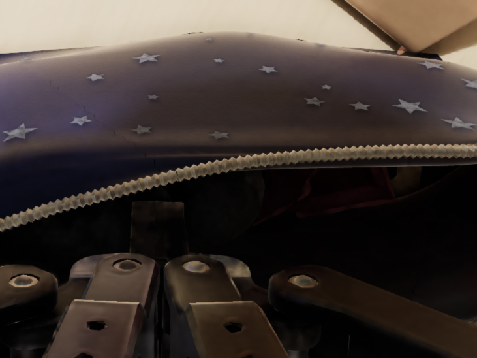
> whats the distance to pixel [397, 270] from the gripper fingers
approx. 8.9 cm
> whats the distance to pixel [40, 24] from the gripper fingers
approx. 11.8 cm
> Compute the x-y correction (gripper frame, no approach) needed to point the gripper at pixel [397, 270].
7.4 cm right; 2.6 cm down
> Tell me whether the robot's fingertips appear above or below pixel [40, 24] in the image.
below
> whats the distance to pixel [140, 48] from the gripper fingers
approx. 7.0 cm
